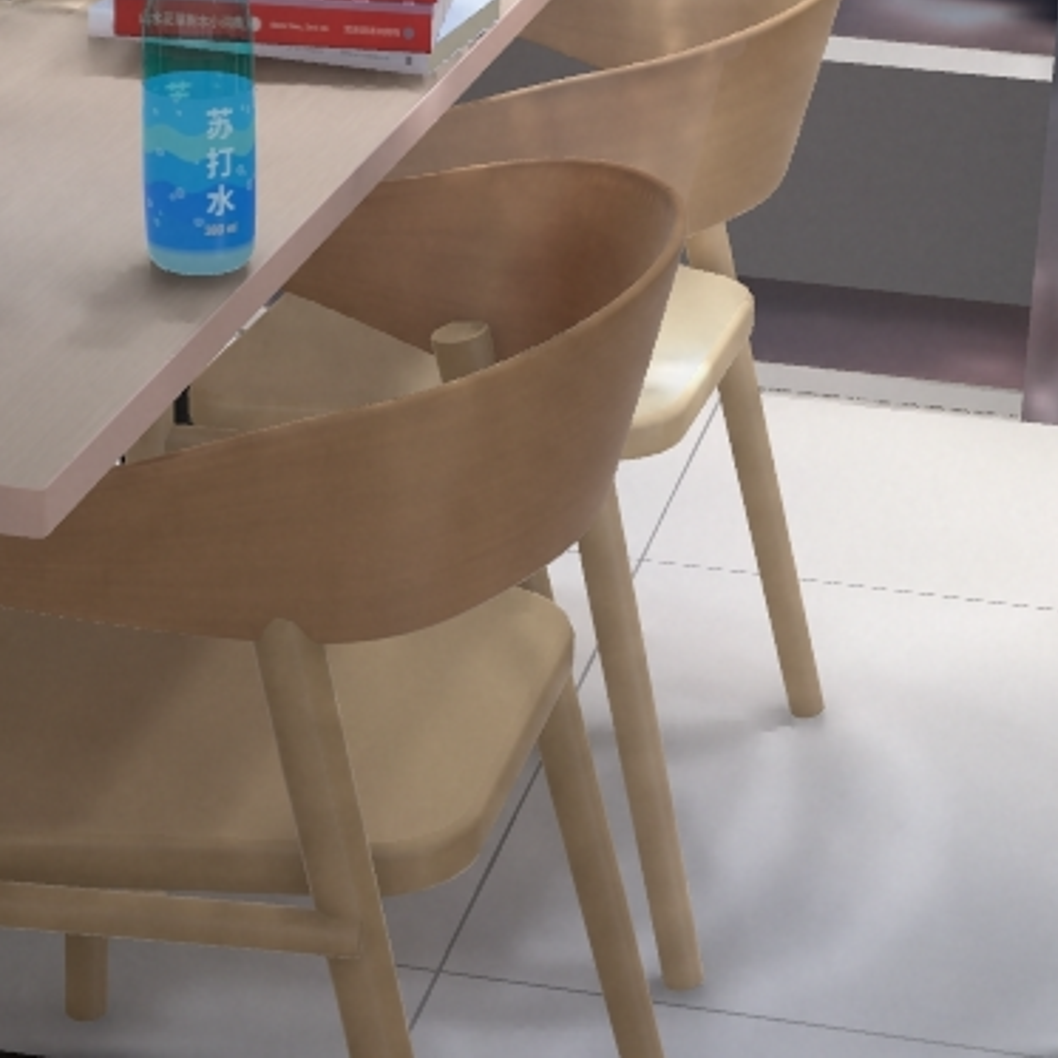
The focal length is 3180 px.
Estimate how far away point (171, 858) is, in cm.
177.8
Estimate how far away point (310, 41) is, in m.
2.067
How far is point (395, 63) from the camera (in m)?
2.088
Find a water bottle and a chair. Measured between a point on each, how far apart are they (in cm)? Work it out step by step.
Water bottle: pixel (208, 171), depth ≈ 168.6 cm
Chair: pixel (199, 693), depth ≈ 194.1 cm
Difference across the image ≈ 29.9 cm
Depth difference = 194.1 − 168.6 = 25.5 cm
Total distance = √(difference across the image² + depth difference²) = √(29.9² + 25.5²) = 39.3 cm
